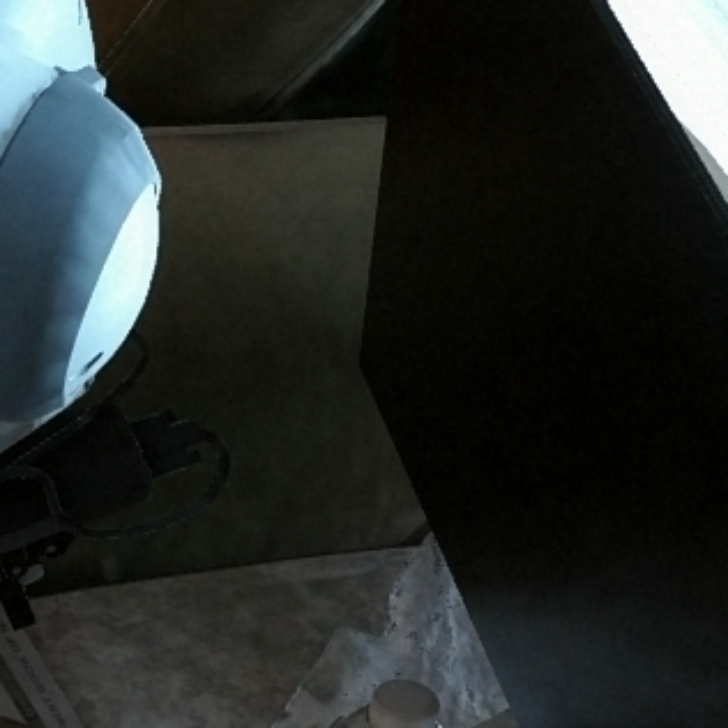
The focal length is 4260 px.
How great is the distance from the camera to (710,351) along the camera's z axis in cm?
162.1

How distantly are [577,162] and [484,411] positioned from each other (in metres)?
0.185

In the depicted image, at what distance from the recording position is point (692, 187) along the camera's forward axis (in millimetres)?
1626

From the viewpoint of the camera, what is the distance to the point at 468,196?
1899 mm

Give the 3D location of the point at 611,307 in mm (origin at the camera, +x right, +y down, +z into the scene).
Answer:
(100, -23, 1726)

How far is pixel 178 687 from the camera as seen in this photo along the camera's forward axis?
203.7cm

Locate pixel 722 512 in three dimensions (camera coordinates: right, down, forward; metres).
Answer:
(0.136, 0.057, 1.623)

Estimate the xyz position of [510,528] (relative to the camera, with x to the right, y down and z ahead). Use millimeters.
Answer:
(65, 73, 1880)

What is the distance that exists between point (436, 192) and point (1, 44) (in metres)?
0.682

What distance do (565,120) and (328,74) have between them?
1.806ft

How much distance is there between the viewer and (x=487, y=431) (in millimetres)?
1901

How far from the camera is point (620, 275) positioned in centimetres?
171.2

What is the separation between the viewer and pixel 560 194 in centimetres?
177.6

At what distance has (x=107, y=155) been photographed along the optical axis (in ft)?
4.064

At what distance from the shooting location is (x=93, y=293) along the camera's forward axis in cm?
123.6
